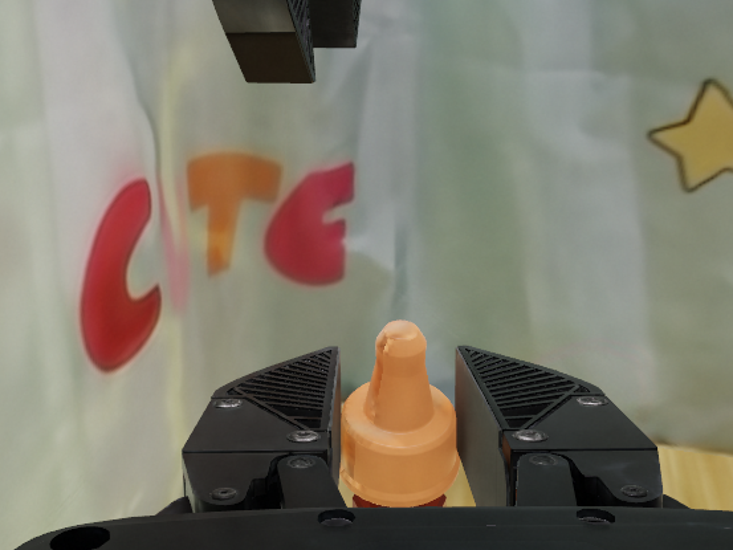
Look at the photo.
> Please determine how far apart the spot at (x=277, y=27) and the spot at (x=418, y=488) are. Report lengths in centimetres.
15.8cm.
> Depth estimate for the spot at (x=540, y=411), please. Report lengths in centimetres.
15.3cm.
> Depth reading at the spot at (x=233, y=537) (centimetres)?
6.8cm.
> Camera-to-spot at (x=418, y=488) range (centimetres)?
18.8cm.
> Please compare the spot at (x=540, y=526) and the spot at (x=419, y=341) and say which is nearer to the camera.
The spot at (x=540, y=526).
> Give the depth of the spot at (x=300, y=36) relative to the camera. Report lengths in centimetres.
26.3cm.
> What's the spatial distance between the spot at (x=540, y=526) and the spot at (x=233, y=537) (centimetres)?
2.7cm.
